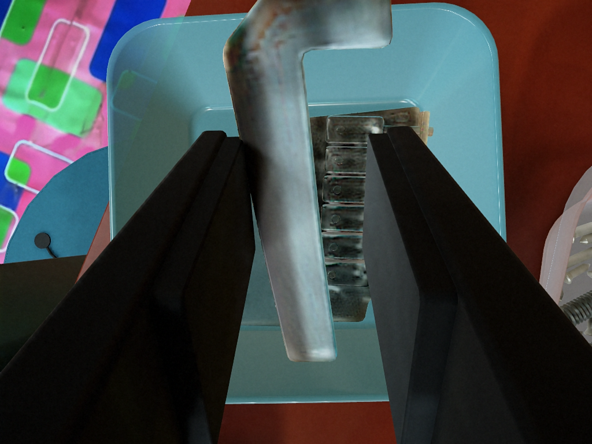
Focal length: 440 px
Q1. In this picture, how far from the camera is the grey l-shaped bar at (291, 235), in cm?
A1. Its depth is about 7.8 cm.

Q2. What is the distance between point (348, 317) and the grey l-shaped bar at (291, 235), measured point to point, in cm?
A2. The distance is about 10.4 cm.

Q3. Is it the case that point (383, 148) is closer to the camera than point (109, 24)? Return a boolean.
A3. True

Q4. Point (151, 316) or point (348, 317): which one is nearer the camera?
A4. Going with point (151, 316).

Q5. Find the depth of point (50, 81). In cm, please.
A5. Around 105.2 cm.

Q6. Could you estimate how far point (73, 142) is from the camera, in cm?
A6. Roughly 104.9 cm.

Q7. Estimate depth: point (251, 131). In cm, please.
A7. Roughly 6.9 cm from the viewpoint.

